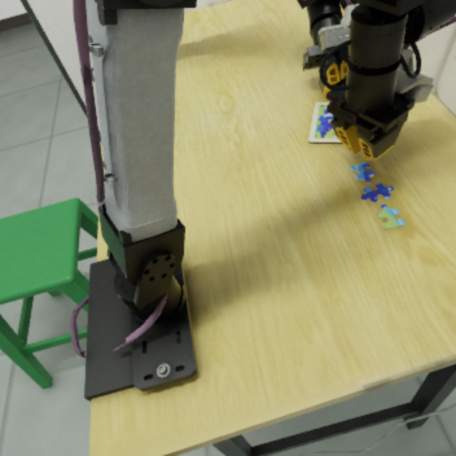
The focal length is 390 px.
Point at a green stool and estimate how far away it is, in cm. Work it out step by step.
Pixel: (45, 261)
Edge pixels: (8, 356), (51, 203)
Apparent size = sqrt((51 - 8)^2 + (356 - 203)^2) = 159 px
Real size: about 42.8 cm
Depth = focal length * real size / apparent size = 390 * 42.8 / 159 = 105.0 cm
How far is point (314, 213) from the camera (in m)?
0.545
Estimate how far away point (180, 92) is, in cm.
79.6
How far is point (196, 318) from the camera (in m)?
0.475
